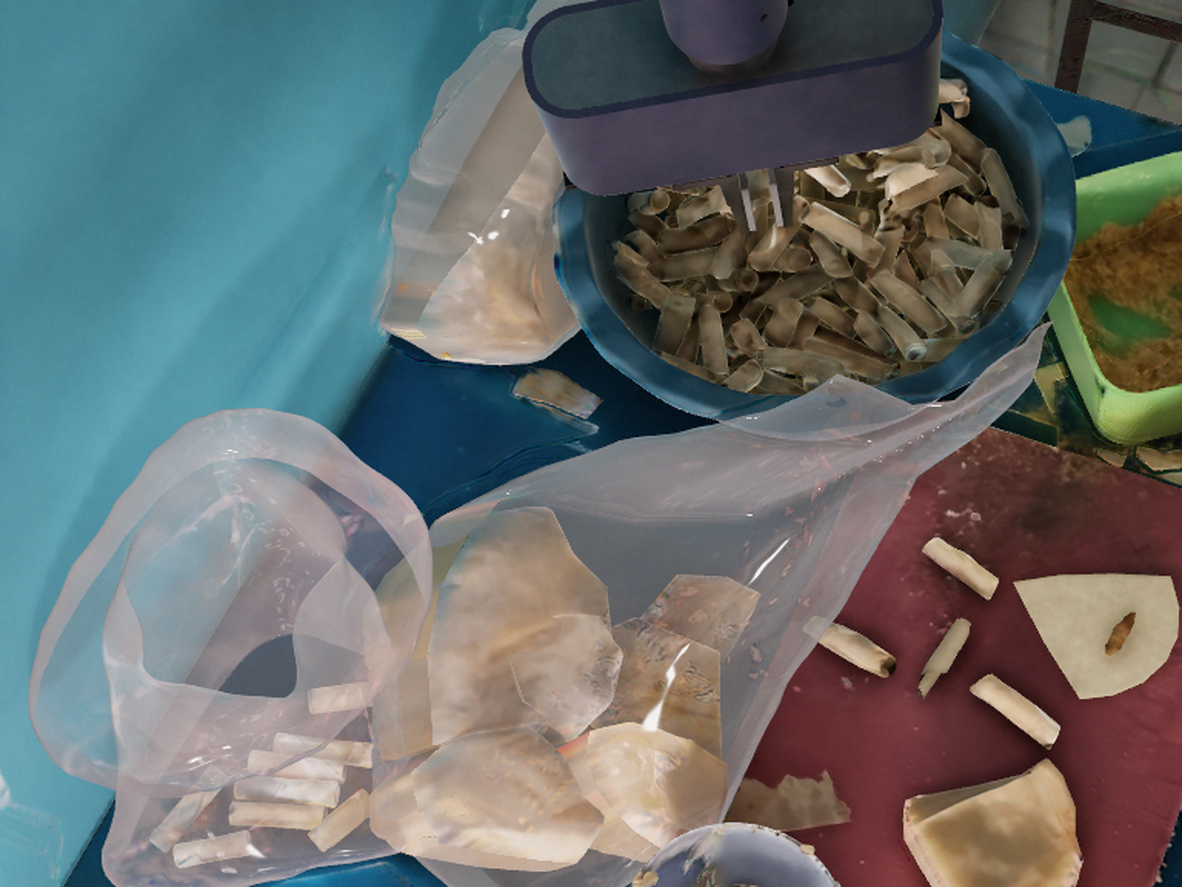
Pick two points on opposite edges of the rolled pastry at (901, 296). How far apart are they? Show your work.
Actual size ≈ 4.1 cm
Endpoints: (875, 274), (941, 329)
Size in pixels = √((941 - 875)² + (329 - 274)²) = 86 px
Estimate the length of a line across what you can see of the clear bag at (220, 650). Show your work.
Actual size ≈ 15.4 cm
Endpoints: (41, 631), (403, 670)
Size in pixels = √((403 - 41)² + (670 - 631)²) = 364 px
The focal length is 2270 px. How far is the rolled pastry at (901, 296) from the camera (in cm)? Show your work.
Distance from the camera = focal length · actual size / size in pixels = 2270 · 4.1 / 86 = 108.2 cm
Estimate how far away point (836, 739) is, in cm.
103.7
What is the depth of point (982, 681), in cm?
103.1
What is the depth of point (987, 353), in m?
1.020
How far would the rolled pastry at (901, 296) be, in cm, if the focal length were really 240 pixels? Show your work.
Distance from the camera = focal length · actual size / size in pixels = 240 · 4.1 / 86 = 11.4 cm
